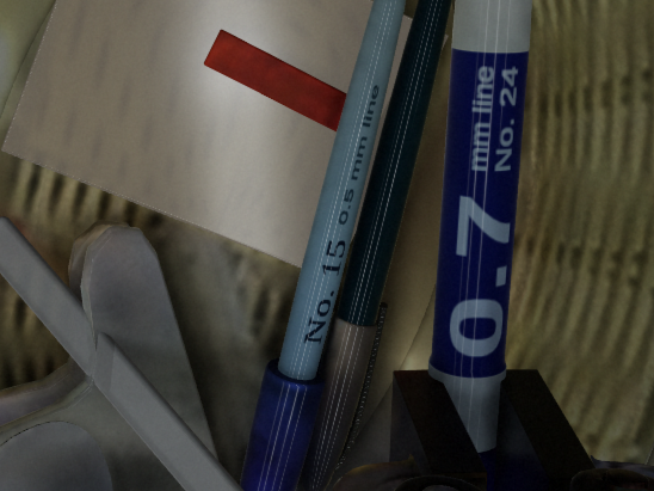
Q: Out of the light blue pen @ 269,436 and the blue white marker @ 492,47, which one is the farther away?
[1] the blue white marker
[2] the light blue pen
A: 2
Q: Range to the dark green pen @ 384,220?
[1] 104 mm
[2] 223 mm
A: 2
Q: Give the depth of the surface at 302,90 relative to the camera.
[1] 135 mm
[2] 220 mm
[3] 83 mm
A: 2
